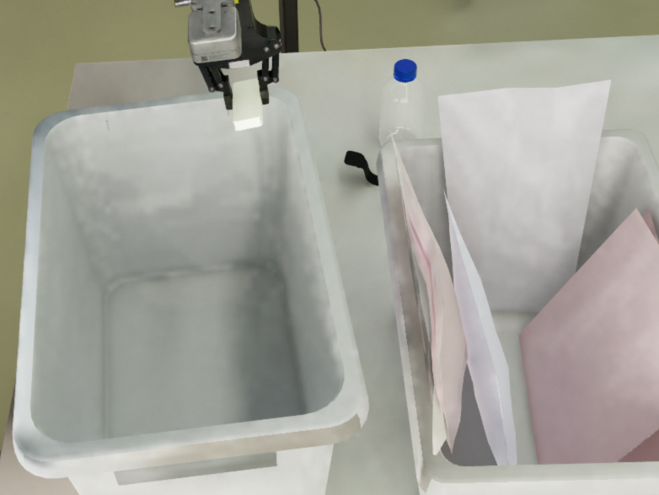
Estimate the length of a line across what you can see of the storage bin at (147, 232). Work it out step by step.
Real size: about 29.6 cm
Edge pixels: (18, 340), (346, 300)
Size in pixels = sqrt((346 - 18)^2 + (340 - 300)^2) = 330 px
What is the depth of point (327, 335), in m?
0.88
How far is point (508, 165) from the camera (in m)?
1.01
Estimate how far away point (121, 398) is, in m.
1.12
